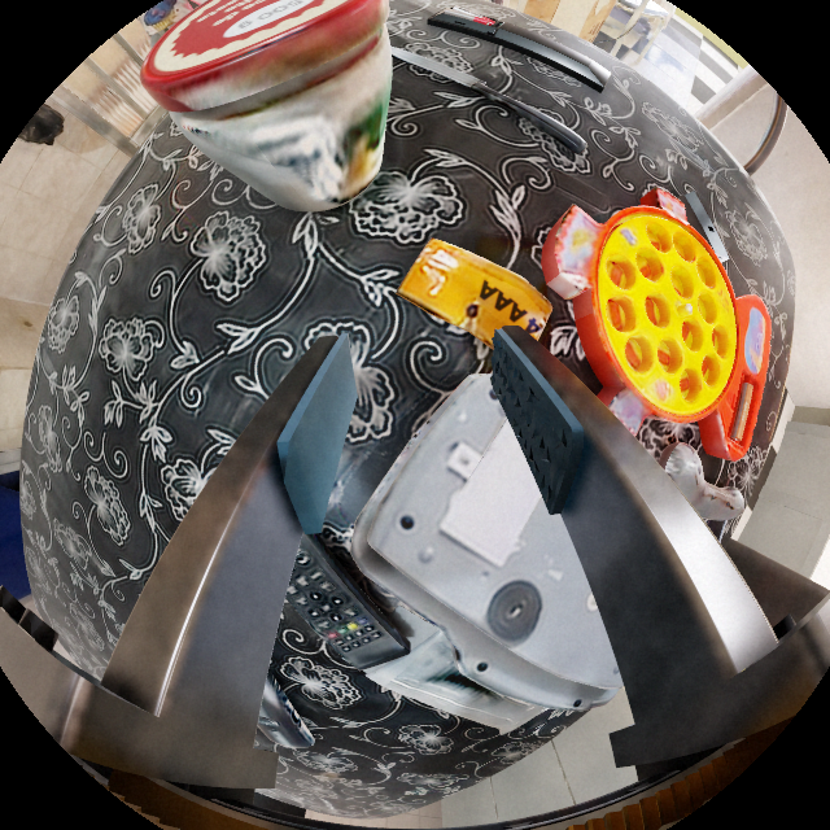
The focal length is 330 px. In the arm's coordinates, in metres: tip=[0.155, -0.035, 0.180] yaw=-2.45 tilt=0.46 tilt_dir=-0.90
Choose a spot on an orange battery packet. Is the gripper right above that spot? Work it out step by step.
Orange battery packet: at (442, 274)
Going straight down, the gripper lands at: (418, 375)
Error right in the image ~ 0.017 m
Error up in the image ~ 0.056 m
Image right, in the arm's axes = (cos(yaw), sin(yaw)) = (cos(-2.45), sin(-2.45)) = (-0.770, -0.638)
Image up, in the arm's axes = (-sin(yaw), cos(yaw)) = (0.638, -0.770)
Move = error right * image right + error up * image up = 0.017 * (-0.770, -0.638) + 0.056 * (0.638, -0.770) = (0.023, -0.054) m
New position = tip + move = (0.155, -0.035) + (0.023, -0.054) = (0.178, -0.089) m
Distance to move = sqrt(0.023**2 + (-0.054)**2) = 0.059 m
Lined up (within 0.02 m)? 0.059 >= 0.02, so no
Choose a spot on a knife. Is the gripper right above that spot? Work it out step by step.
Knife: at (537, 117)
Going straight down, the gripper lands at: (418, 375)
Error right in the image ~ 0.098 m
Error up in the image ~ 0.189 m
Image right, in the arm's axes = (cos(yaw), sin(yaw)) = (cos(-2.45), sin(-2.45)) = (-0.770, -0.638)
Image up, in the arm's axes = (-sin(yaw), cos(yaw)) = (0.638, -0.770)
Move = error right * image right + error up * image up = 0.098 * (-0.770, -0.638) + 0.189 * (0.638, -0.770) = (0.045, -0.208) m
New position = tip + move = (0.155, -0.035) + (0.045, -0.208) = (0.200, -0.243) m
Distance to move = sqrt(0.045**2 + (-0.208)**2) = 0.213 m
Lined up (within 0.02 m)? 0.213 >= 0.02, so no
